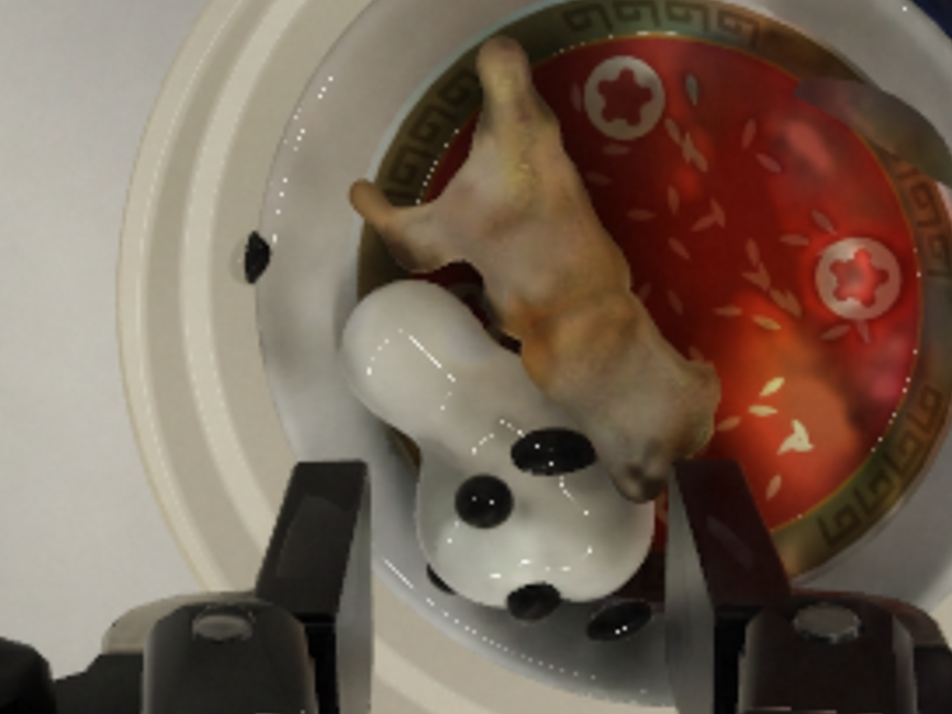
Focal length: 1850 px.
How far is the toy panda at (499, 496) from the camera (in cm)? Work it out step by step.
Real size ~ 3.9 cm
Opposite edges: (344, 329), (593, 597)
Size in pixels = sqrt((593 - 344)**2 + (597 - 329)**2) = 366 px
Distance = focal length * real size / size in pixels = 1850 * 3.9 / 366 = 19.7 cm
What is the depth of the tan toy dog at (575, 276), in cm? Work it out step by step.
Real size ~ 3.7 cm
Opposite edges: (466, 161), (713, 421)
Size in pixels = sqrt((713 - 466)**2 + (421 - 161)**2) = 359 px
Distance = focal length * real size / size in pixels = 1850 * 3.7 / 359 = 19.1 cm
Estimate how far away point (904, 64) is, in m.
0.174
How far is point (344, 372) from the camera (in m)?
0.202
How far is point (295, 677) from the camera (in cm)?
12.8
